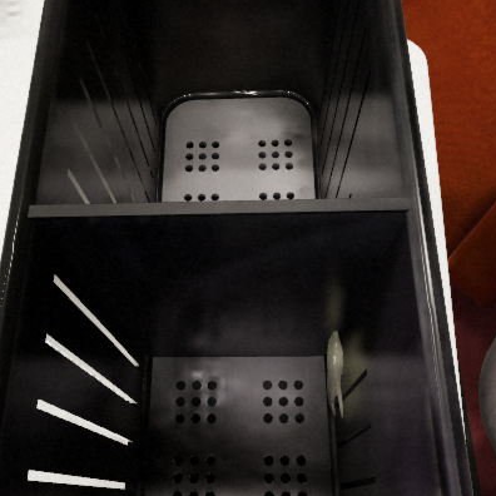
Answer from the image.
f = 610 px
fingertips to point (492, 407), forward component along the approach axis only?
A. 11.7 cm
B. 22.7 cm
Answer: B. 22.7 cm
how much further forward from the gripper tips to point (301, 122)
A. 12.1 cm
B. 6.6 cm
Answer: A. 12.1 cm
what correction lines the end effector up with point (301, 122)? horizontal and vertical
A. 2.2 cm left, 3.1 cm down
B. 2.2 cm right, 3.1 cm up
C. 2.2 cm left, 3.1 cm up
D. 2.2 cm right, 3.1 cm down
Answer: B. 2.2 cm right, 3.1 cm up
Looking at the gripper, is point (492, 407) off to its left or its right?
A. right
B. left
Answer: A. right
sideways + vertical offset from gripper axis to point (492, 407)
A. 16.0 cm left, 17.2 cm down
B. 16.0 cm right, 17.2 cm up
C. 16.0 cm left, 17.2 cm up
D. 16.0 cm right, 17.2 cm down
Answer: D. 16.0 cm right, 17.2 cm down
